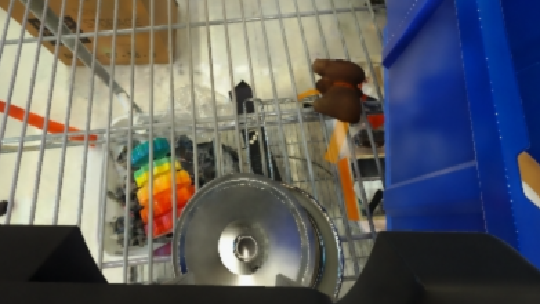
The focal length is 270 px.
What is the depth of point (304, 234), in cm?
19.4
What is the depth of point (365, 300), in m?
0.050
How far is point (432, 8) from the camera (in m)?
0.188
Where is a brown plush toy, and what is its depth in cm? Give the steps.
Location: (348, 79)
Opposite edges: (300, 94), (360, 120)
Span in the image = √((360 − 300)² + (120 − 94)²) = 65 px
Actual span ≈ 5.9 cm
Distance = focal length × actual span / span in the image = 270 × 5.9 / 65 = 24.5 cm
